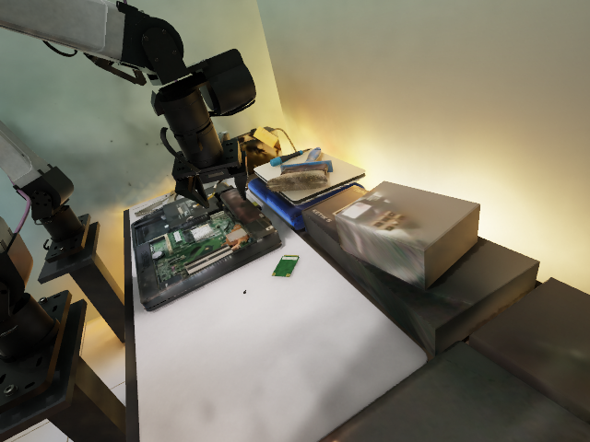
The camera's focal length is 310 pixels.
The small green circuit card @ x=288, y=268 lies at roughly 484 millimeters from the camera.
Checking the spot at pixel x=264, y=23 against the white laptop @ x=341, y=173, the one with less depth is the white laptop @ x=341, y=173.
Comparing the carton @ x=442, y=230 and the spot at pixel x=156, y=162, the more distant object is the spot at pixel x=156, y=162.
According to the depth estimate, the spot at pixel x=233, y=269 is 510 millimeters from the camera.
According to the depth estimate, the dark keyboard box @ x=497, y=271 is 340 millimeters from the camera.
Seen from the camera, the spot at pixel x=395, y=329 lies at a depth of 355 millimeters.
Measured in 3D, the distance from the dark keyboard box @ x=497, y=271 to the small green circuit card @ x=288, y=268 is 273 millimeters.
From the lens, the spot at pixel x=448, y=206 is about 367 millimeters away.
